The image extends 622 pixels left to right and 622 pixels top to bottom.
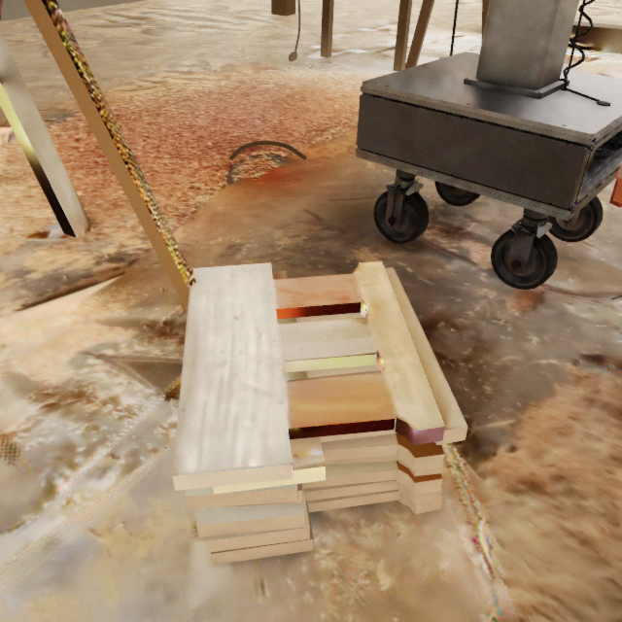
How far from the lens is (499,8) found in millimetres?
1296

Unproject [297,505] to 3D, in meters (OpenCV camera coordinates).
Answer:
(-0.018, 0.268, 0.835)

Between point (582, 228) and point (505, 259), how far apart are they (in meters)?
0.357

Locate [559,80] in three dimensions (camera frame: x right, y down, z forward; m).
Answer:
(0.575, -0.534, 1.406)

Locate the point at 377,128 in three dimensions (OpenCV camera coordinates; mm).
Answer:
(153, -419, 1399)

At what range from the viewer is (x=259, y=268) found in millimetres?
1101

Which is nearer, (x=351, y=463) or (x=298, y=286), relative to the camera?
(x=351, y=463)

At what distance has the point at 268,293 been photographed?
103.8 centimetres

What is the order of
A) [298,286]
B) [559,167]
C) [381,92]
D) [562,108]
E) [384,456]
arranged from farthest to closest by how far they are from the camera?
1. [381,92]
2. [562,108]
3. [559,167]
4. [298,286]
5. [384,456]

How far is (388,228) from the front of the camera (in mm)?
1616

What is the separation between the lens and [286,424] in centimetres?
79.6

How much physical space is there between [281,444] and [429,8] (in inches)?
101.30

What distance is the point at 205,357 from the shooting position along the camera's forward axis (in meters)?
0.906

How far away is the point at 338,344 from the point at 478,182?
22.94 inches

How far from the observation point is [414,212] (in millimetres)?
1522

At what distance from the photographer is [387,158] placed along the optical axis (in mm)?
1420

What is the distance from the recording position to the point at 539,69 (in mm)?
1301

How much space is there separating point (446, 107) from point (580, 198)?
33.1 cm

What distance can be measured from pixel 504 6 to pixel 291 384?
38.12 inches

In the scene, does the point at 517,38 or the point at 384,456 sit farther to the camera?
the point at 517,38

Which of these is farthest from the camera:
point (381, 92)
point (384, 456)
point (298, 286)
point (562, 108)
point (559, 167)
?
point (381, 92)

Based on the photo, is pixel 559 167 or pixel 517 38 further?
pixel 517 38

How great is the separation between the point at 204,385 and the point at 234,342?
0.327 feet
